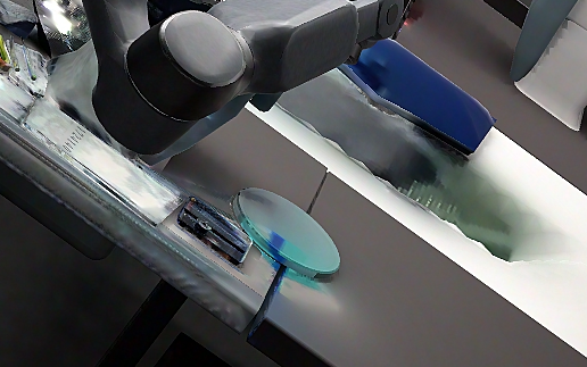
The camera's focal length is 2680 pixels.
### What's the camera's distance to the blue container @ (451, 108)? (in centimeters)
384 cm from the camera.

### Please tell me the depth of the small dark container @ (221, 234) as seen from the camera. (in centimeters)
Close to 312 cm.

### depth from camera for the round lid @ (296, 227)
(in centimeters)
Around 326 cm.

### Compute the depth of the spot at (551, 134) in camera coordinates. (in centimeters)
It's about 414 cm away.

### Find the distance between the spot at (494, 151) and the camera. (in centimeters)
Around 393 cm.

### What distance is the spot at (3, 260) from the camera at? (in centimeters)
About 363 cm.

